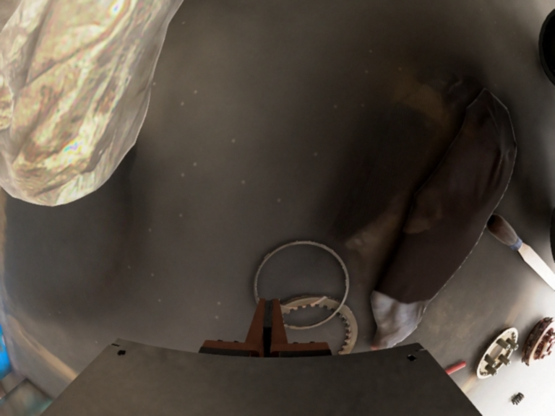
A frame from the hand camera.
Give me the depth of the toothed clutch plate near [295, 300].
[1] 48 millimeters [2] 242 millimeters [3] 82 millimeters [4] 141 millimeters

2

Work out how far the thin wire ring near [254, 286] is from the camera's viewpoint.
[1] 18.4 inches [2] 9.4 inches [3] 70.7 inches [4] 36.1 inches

2

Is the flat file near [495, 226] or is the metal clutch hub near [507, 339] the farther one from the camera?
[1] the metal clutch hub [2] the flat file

1

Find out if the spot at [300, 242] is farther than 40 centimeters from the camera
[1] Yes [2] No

2

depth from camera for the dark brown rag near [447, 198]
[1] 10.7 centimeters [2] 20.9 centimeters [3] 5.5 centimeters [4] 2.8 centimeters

2

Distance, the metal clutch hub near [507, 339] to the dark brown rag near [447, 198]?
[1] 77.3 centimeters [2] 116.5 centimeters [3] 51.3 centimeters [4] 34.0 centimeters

4

